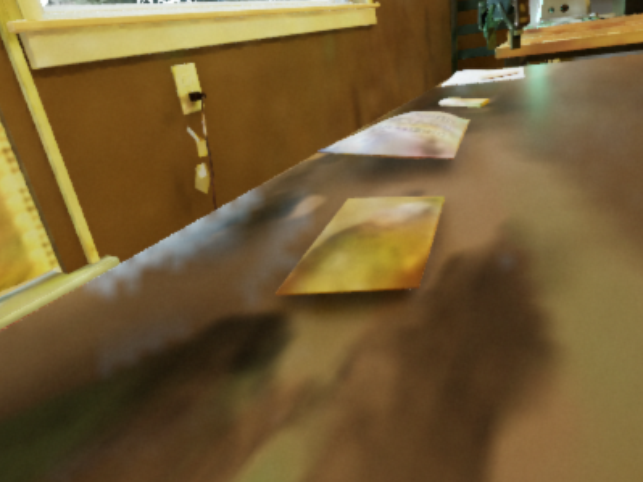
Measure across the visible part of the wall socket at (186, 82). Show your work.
True size: about 11.9 cm
Endpoints: (182, 64), (194, 112)
Apparent size = sqrt((194 - 182)^2 + (112 - 64)^2) = 49 px
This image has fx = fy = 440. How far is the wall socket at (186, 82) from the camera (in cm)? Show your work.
Depth = focal length * true size / apparent size = 440 * 11.9 / 49 = 106.9 cm
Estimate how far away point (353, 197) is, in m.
0.403
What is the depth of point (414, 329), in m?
0.216
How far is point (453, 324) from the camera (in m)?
0.214
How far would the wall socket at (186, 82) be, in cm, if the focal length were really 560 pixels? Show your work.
Depth = focal length * true size / apparent size = 560 * 11.9 / 49 = 136.0 cm
